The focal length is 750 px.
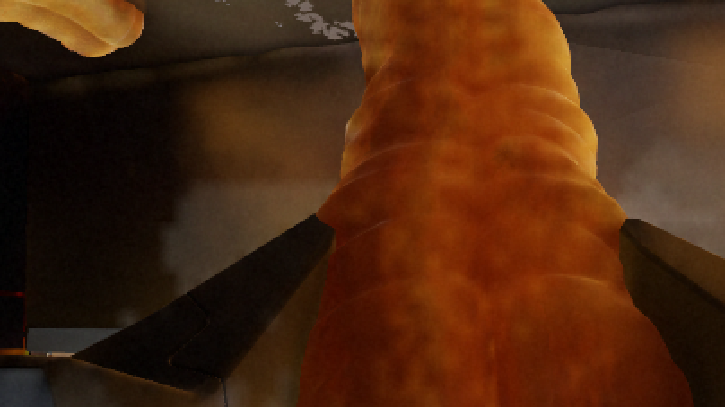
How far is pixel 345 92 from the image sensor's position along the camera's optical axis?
1.065 feet

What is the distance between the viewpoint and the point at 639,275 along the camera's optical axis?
0.092 meters

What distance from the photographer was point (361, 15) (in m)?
0.166

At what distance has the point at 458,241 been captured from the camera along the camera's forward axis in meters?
0.092

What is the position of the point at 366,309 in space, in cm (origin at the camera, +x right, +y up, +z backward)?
(0.1, -1.2, -8.2)

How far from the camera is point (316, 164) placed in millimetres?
322

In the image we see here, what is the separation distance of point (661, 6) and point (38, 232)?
29.7 cm

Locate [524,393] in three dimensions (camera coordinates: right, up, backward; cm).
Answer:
(1.7, -1.9, -7.5)

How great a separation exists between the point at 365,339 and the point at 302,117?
0.842 ft

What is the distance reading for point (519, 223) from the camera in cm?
9.3

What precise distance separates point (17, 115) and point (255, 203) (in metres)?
0.142

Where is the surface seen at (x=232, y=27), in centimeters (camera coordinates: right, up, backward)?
(-5.5, 7.5, -32.4)

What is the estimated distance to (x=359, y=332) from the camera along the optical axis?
80 millimetres

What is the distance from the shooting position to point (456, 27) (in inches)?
5.69

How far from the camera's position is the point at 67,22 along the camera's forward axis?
298 mm

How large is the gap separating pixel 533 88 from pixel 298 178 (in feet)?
0.665

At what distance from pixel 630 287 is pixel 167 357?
0.197 feet
